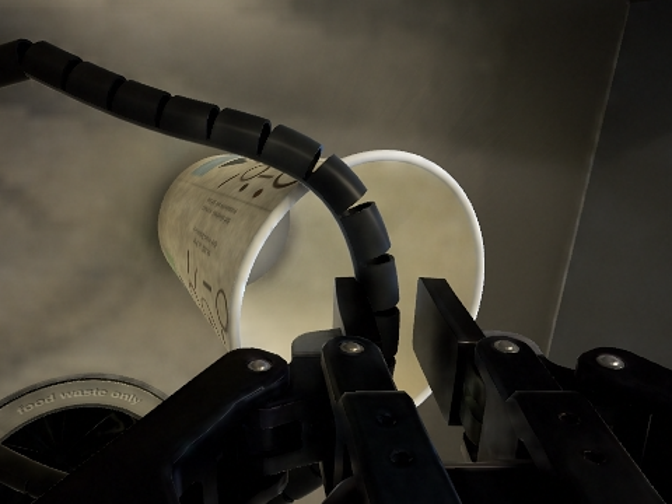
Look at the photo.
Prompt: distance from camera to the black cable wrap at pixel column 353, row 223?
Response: 6.1 inches

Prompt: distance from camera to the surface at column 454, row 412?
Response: 5.6 inches

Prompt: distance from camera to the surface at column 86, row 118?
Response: 9.3 inches

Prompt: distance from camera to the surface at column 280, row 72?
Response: 10.8 inches

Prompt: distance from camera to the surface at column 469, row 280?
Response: 8.2 inches

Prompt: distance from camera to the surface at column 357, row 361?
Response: 4.7 inches

